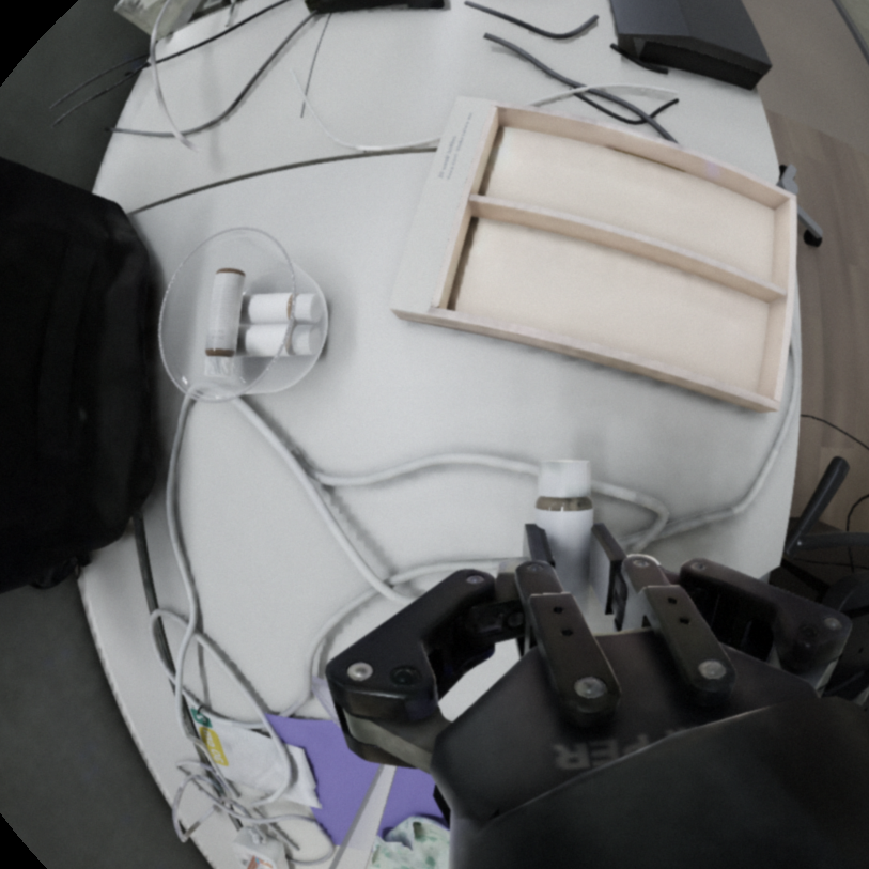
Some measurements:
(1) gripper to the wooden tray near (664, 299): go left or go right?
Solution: Right
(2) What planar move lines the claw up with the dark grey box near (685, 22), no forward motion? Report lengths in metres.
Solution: Right 0.140 meters, up 0.392 meters
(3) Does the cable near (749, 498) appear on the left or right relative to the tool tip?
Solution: Right
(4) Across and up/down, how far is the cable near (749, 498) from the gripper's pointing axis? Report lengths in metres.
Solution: Right 0.172 meters, down 0.021 meters
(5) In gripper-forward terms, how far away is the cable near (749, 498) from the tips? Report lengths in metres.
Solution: 0.106 meters
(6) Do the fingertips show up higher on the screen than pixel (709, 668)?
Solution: Yes
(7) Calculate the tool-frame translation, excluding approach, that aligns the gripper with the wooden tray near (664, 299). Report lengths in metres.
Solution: Right 0.097 meters, up 0.123 meters
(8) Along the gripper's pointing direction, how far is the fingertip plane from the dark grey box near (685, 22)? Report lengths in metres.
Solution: 0.108 meters
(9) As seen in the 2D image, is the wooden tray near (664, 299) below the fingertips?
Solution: No
